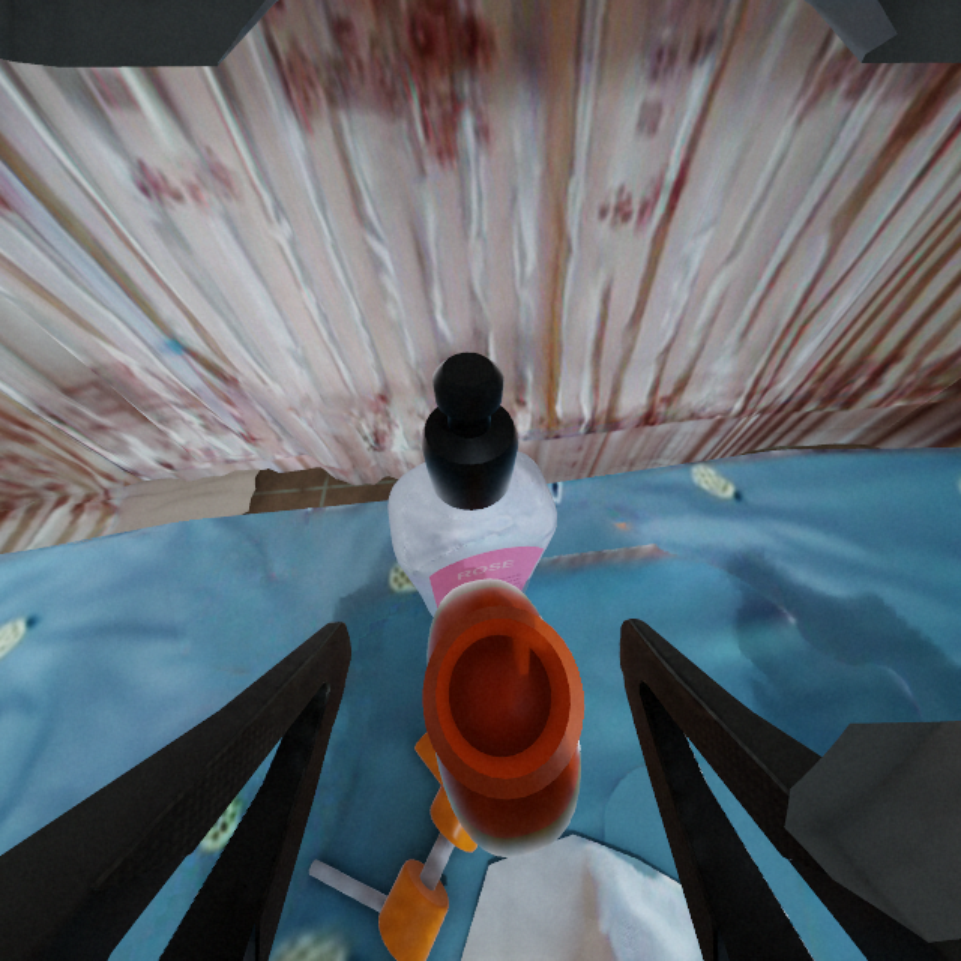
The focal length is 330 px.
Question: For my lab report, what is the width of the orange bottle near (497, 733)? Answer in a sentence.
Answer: Side to side, the width of the orange bottle near (497, 733) is about 0.023 m.

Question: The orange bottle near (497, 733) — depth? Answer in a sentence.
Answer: Looking through the camera, the orange bottle near (497, 733) is about 0.060 m away.

